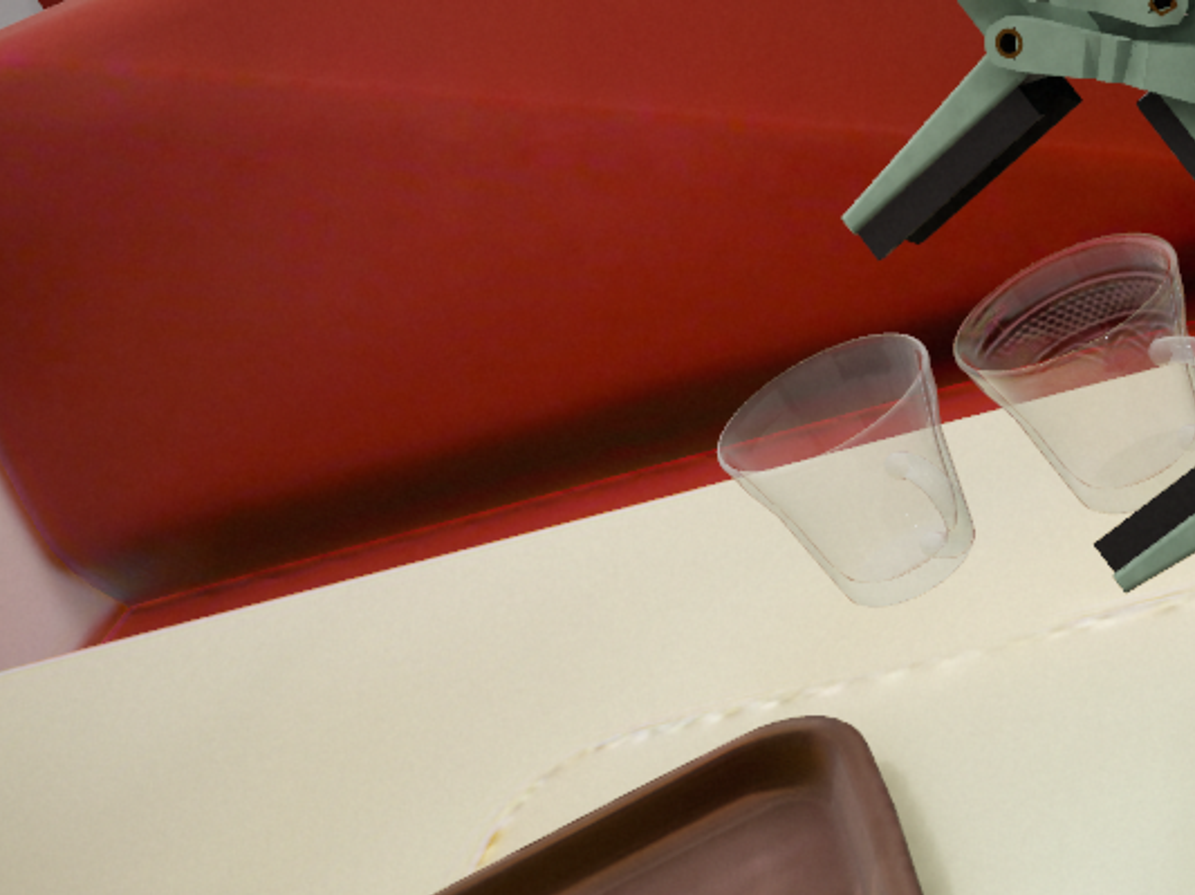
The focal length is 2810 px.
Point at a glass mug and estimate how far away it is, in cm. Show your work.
Position in the image: (1050, 364)
Edges: (1024, 431), (1185, 308)
Span in pixels = √((1185 - 1024)² + (431 - 308)²) = 203 px
True span ≈ 7.1 cm
Distance from the camera = focal length × true span / span in pixels = 2810 × 7.1 / 203 = 98.3 cm
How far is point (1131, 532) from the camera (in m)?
0.575
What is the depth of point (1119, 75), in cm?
54.6
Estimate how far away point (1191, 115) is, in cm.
54.4
